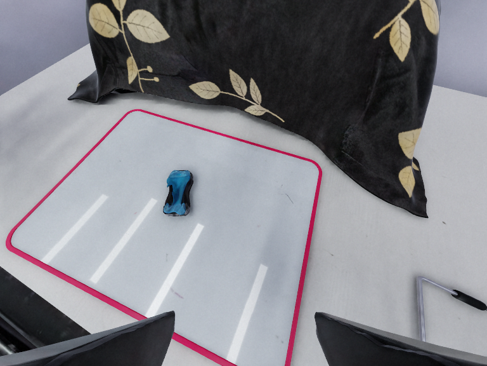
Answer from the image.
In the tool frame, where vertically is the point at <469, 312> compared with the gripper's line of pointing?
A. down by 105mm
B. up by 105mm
A
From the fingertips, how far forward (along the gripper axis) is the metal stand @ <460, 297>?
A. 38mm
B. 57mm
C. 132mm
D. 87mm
D
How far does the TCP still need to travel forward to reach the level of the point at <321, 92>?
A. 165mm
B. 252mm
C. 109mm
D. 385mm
A
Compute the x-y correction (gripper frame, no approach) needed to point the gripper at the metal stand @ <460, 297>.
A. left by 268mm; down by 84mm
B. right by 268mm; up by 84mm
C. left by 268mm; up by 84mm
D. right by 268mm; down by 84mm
D
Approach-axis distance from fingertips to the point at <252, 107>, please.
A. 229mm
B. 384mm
A
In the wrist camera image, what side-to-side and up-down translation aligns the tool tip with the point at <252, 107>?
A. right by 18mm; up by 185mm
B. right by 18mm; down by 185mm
A
